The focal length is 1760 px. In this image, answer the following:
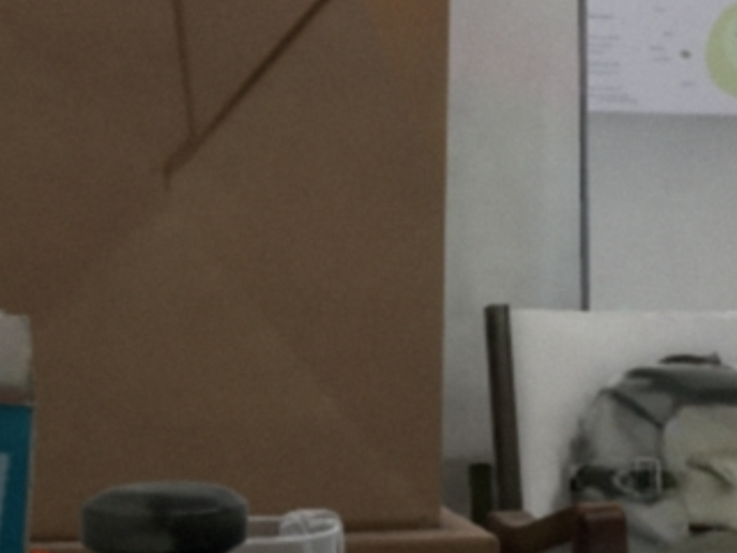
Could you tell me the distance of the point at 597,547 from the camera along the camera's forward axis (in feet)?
4.200

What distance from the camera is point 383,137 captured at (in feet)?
4.795

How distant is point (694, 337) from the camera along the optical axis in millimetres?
1731

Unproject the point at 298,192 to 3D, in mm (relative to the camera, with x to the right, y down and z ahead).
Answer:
(-58, -69, 1445)

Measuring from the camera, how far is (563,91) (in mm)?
1835

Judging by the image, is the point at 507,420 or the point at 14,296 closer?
the point at 14,296

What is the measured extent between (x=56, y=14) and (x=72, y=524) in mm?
405

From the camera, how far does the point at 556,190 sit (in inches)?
72.17

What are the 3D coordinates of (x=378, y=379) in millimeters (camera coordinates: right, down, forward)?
(9, 84, 1454)

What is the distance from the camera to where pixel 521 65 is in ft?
5.997

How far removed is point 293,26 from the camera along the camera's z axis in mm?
1448

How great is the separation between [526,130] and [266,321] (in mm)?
501

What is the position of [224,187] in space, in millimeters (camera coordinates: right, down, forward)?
(-117, -72, 1433)

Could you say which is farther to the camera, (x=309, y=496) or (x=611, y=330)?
(x=611, y=330)

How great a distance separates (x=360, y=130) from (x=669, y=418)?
40.8 centimetres

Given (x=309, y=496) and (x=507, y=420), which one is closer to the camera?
(x=309, y=496)

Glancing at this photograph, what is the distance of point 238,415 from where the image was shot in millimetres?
1429

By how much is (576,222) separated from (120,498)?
55.60 inches

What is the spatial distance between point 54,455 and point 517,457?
1.489ft

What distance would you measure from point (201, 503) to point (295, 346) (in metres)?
0.985

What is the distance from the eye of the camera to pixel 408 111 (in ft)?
4.813
